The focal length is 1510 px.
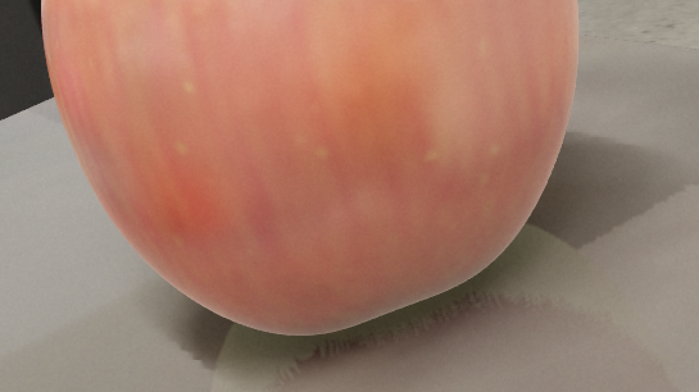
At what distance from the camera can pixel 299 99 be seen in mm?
188

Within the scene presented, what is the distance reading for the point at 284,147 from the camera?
191mm

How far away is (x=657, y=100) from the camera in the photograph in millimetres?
269

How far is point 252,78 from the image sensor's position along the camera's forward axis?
7.38 inches

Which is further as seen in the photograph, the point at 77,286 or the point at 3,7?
the point at 3,7

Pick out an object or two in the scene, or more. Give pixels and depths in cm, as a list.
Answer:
- apple [377, 89]: 18.9 cm

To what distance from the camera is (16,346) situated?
0.836ft

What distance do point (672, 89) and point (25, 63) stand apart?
811 millimetres

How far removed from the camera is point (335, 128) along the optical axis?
190 mm

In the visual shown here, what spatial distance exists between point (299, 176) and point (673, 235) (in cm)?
6.0

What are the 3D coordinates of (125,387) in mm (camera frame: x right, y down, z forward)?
(-34, 29, 227)

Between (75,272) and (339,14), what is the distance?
0.112m

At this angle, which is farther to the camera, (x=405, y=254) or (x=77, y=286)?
(x=77, y=286)

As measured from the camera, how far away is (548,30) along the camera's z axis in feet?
0.668

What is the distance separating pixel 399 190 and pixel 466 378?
0.086ft

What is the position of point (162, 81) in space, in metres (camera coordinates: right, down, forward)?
(-0.024, -0.015, 0.191)

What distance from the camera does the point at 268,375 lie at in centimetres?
21.6

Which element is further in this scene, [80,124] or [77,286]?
[77,286]
